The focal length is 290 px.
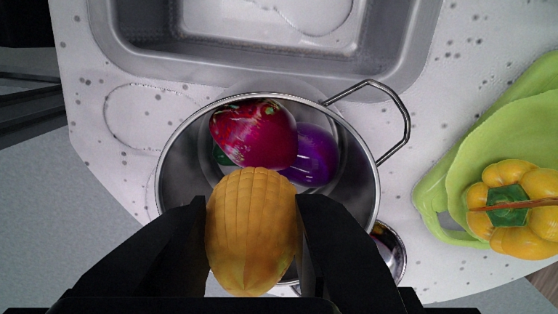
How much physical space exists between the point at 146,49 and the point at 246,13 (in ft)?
0.29

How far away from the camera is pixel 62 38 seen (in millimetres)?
160

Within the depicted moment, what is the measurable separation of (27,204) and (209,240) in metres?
1.05

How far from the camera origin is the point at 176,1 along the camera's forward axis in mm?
212

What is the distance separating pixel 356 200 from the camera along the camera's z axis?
0.467 feet

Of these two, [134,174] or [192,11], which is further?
[192,11]

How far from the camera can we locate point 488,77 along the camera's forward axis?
0.16 meters

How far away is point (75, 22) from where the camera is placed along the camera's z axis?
15.7 centimetres

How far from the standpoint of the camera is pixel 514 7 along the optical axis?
0.493 feet

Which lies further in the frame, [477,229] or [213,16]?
[213,16]

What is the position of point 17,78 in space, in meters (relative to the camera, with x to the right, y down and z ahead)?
(-0.485, -0.145, 0.529)

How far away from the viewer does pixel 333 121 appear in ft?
0.56

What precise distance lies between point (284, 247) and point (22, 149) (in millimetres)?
984

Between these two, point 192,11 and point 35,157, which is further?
point 35,157

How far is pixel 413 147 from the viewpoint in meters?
0.18

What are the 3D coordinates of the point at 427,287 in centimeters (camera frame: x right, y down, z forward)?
(11.5, 10.1, 22.2)

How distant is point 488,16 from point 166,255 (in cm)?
18.9
